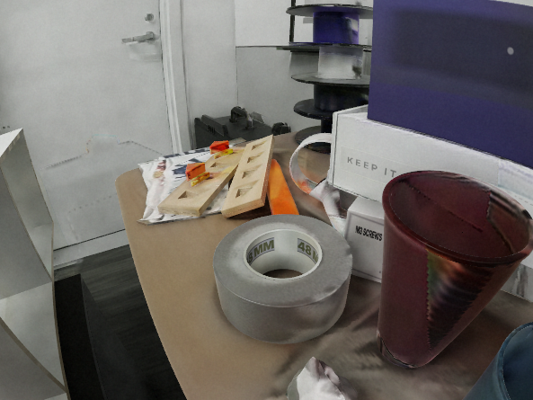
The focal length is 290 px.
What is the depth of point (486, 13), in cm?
14.1
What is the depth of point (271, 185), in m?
0.388
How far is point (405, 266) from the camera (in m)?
0.130
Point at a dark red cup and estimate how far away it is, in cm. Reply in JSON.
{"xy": [424, 293], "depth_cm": 12.5}
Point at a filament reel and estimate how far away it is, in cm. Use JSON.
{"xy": [338, 61], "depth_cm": 52.2}
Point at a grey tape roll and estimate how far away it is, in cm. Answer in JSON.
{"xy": [269, 244], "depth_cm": 26.3}
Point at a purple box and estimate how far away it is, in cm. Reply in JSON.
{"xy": [477, 58], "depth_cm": 15.8}
